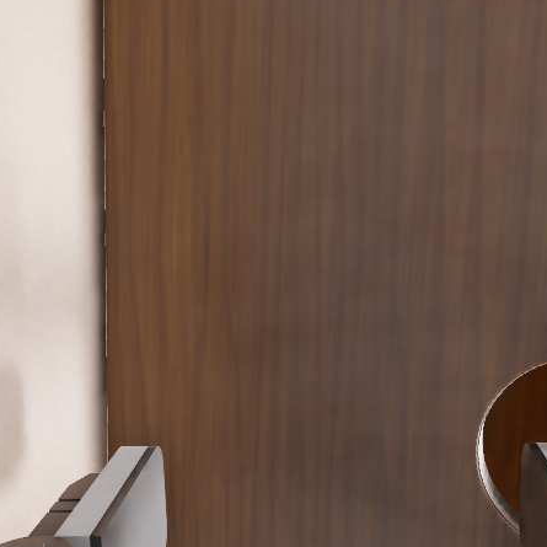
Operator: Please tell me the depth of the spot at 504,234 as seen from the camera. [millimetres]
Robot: 156 mm
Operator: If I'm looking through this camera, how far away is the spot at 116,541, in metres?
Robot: 0.121 m
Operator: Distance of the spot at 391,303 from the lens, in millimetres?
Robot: 166 mm
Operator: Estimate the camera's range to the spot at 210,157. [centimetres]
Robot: 17.5 cm
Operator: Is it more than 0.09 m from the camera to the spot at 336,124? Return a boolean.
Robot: True
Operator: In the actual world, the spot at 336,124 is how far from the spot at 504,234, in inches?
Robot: 1.6 in
